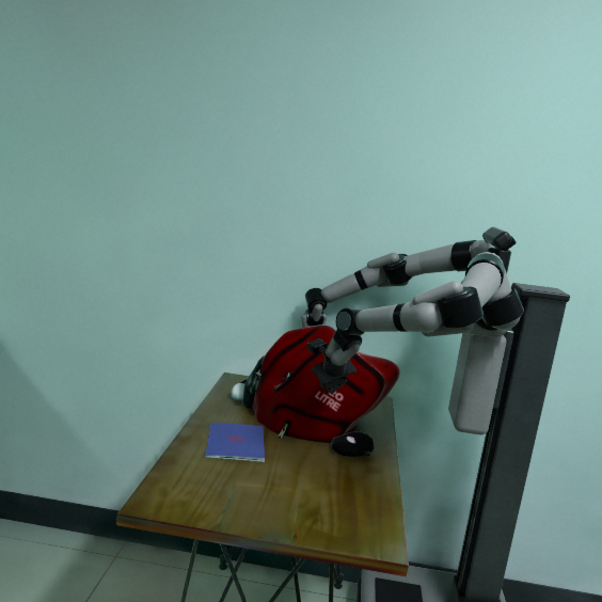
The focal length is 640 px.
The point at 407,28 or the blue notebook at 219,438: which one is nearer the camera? blue notebook at 219,438
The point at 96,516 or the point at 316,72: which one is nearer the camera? point at 316,72
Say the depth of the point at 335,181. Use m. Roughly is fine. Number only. 2.1
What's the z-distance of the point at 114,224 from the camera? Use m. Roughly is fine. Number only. 2.2
